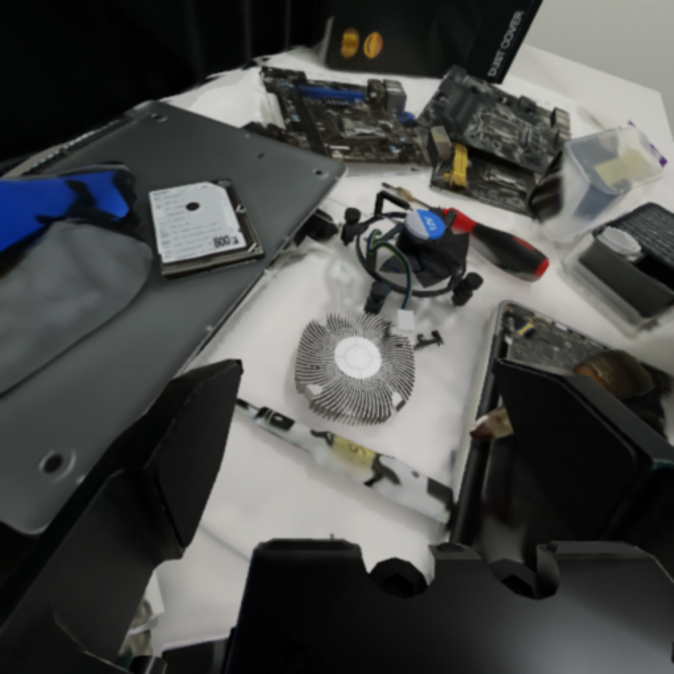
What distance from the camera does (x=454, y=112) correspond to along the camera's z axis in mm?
460

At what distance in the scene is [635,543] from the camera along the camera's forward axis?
0.063 metres

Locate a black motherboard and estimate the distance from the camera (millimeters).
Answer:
(533,127), 516 millimeters

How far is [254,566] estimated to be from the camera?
0.028 metres

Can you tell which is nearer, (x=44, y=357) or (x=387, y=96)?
(x=44, y=357)

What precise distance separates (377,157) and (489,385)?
30.8 centimetres

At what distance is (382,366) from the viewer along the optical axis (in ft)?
0.756

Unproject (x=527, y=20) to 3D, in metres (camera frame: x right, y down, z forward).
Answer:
(0.309, -0.514, 0.534)

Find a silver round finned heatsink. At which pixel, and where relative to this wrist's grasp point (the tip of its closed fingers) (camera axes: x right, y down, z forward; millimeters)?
[373,366], offset (14, 11, 117)

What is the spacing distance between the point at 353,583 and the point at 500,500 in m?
0.213

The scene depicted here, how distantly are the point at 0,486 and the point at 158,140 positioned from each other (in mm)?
300

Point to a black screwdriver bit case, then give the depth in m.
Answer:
(640, 244), 0.330 m

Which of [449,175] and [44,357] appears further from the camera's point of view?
[449,175]

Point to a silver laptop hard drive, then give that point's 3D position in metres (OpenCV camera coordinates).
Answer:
(200, 213), at (-0.102, -0.092, 0.247)

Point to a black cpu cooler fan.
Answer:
(425, 241)

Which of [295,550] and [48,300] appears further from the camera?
[48,300]

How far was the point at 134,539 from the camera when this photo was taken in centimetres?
6.1

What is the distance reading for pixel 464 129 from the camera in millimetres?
445

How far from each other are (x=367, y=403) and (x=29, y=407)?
0.185 metres

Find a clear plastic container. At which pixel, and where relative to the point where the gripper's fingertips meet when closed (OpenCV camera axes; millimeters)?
(615,162), offset (292, -199, 248)

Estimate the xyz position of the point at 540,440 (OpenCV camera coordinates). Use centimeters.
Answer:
(5.2, 2.6, 8.3)

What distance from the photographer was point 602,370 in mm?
254

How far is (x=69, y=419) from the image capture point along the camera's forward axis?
16.8 cm
